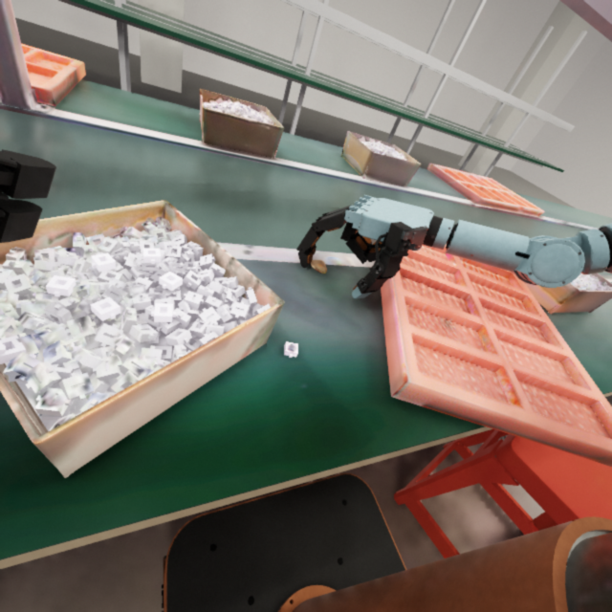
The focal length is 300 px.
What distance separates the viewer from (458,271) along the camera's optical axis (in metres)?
0.617

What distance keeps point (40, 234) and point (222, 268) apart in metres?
0.168

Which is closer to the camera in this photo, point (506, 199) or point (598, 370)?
point (598, 370)

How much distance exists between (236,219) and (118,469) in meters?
0.441

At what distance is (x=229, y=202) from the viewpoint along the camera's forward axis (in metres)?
0.606

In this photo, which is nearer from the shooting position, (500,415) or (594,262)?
(500,415)

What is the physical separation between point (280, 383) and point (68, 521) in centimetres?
19.2

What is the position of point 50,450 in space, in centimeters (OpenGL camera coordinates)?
(-15.3, -8.7, -18.2)

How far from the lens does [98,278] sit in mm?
277

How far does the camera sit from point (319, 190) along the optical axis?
807mm

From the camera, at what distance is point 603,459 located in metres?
0.385

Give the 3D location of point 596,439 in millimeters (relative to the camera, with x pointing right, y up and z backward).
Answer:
(361, -166, -378)

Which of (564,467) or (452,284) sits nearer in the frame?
(452,284)

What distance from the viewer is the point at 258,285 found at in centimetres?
32.9

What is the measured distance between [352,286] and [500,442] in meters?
0.683

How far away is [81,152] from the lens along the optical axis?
56.8 centimetres

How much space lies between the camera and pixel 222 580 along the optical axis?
551mm

